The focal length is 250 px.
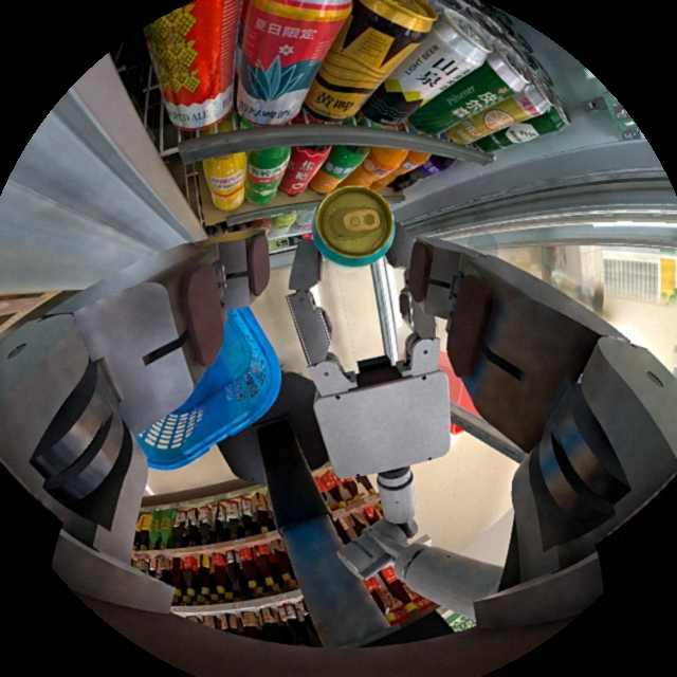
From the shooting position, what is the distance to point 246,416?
492 millimetres

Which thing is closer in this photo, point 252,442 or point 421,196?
point 421,196

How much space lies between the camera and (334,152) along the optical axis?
1.043 feet

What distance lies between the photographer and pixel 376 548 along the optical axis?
0.29 metres

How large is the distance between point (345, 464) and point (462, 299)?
27.7cm

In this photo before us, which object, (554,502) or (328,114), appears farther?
(328,114)

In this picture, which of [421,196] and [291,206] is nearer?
[291,206]

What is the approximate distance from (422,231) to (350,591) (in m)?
0.82

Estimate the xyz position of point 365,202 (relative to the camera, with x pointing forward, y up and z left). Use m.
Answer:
(0.165, 0.099, -0.020)

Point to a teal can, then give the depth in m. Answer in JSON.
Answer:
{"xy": [339, 226], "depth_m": 0.169}

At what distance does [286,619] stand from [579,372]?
1.08 meters

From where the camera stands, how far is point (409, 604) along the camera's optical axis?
48.5 cm

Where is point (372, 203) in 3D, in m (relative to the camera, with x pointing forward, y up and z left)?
(0.166, 0.099, -0.025)

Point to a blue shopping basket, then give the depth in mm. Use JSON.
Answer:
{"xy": [222, 414], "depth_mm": 527}

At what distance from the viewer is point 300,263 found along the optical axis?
9.38 inches

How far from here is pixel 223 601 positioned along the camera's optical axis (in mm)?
595

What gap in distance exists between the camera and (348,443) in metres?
0.28

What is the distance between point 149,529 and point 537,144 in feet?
6.19

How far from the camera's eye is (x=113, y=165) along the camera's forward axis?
0.274 feet
